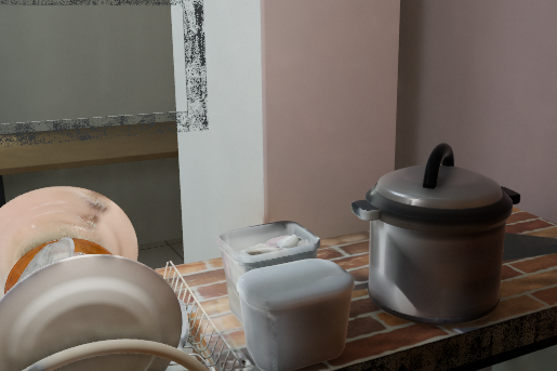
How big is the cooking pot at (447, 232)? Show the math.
Real span ≈ 31.4 cm
Opposite edges: (411, 322), (447, 143)
Span in pixels = √((447 - 411)² + (322 - 143)²) = 183 px
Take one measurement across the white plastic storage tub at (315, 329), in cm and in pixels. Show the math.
Real span ≈ 15.7 cm
Opposite edges: (244, 334), (347, 332)
Span in pixels = √((347 - 244)² + (334 - 332)²) = 103 px
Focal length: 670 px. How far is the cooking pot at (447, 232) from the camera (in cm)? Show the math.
Depth = focal length × real span / span in pixels = 670 × 31.4 / 183 = 115.0 cm
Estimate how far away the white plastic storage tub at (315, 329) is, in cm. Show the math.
Depth = focal length × real span / span in pixels = 670 × 15.7 / 103 = 102.1 cm
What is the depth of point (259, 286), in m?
0.989
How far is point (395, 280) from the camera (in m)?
1.148
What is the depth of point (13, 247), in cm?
112.5
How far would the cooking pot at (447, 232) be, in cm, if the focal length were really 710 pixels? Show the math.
Depth = focal length × real span / span in pixels = 710 × 31.4 / 183 = 121.8 cm
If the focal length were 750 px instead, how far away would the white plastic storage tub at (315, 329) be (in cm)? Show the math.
Depth = focal length × real span / span in pixels = 750 × 15.7 / 103 = 114.3 cm
